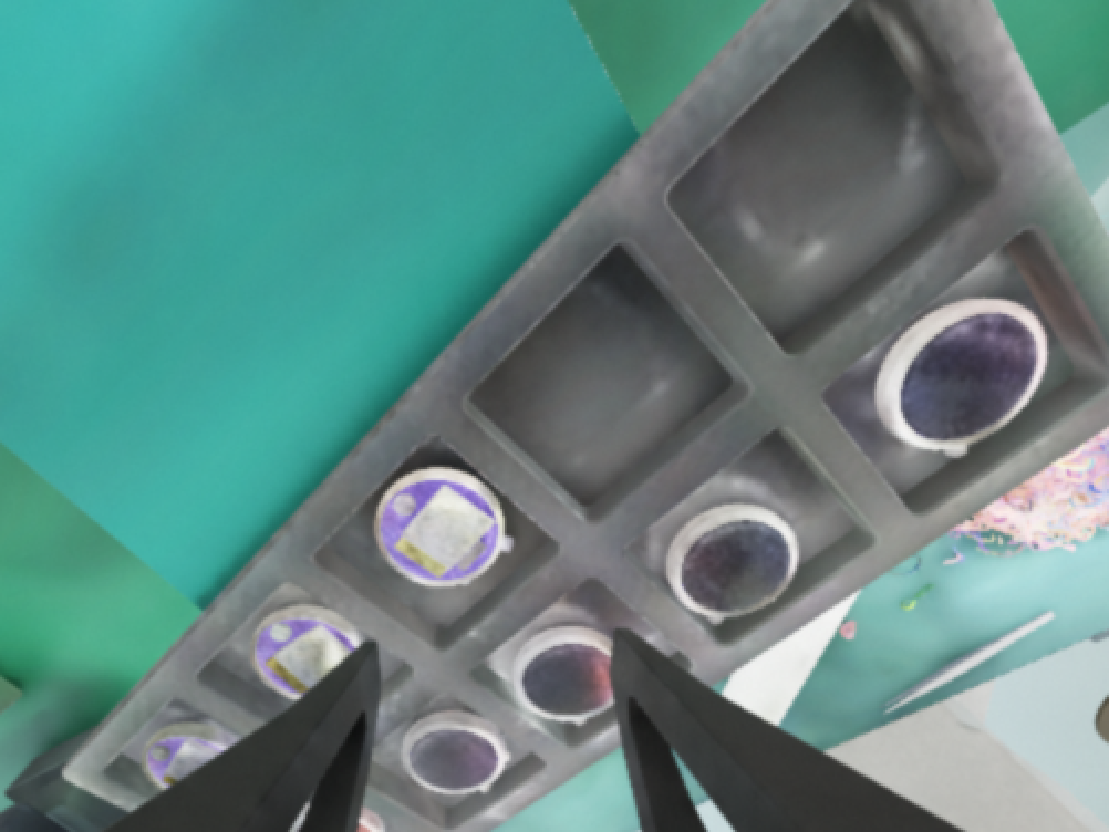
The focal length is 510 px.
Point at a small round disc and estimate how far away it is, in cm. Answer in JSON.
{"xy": [446, 507], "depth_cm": 17.1}
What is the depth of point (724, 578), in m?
0.182
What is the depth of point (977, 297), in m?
0.152
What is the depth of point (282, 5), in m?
0.136
